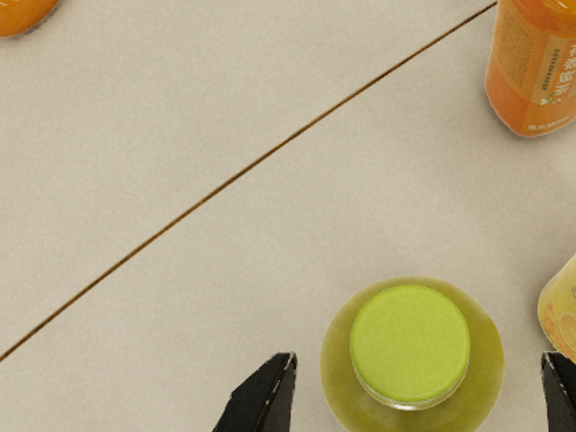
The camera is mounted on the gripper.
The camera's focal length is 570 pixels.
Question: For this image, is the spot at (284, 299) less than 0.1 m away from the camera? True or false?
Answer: false

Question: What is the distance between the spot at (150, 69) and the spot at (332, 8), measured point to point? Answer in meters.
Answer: approx. 0.137 m

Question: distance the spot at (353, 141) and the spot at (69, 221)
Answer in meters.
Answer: approx. 0.193 m

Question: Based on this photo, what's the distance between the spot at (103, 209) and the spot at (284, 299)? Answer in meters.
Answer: approx. 0.136 m

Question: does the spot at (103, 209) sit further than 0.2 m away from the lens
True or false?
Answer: true

